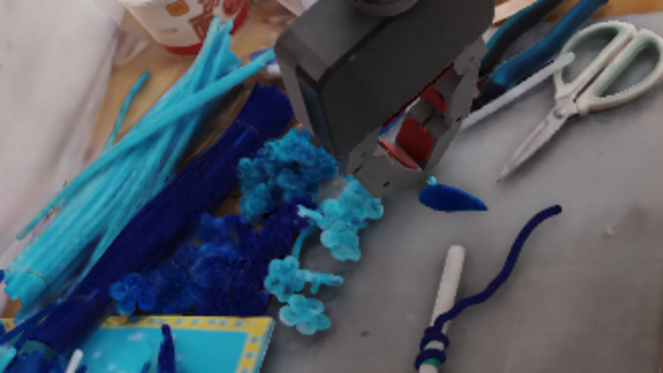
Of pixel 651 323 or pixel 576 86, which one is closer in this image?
pixel 651 323

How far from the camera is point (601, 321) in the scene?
763 mm

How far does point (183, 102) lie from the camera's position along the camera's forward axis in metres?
0.987

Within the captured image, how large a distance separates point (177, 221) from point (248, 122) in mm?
110

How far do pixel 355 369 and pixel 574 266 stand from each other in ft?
0.560

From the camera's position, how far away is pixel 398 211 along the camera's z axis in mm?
892

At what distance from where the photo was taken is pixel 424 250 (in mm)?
857

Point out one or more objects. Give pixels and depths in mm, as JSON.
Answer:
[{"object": "light blue card", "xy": [110, 363], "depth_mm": 874}]

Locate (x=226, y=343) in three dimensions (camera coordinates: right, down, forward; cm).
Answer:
(-7.8, 11.7, 84.8)

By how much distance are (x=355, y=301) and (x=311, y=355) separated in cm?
5.3

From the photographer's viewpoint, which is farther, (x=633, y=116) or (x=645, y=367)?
(x=633, y=116)

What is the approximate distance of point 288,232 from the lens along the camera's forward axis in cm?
90.8

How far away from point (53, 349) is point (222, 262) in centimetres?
15.1

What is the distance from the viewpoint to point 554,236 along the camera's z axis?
822 mm

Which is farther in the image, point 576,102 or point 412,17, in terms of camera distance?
point 576,102

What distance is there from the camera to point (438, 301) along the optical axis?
0.803 meters

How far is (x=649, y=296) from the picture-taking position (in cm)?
76.2

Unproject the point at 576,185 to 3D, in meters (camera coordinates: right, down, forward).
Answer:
(0.181, -0.001, 0.844)
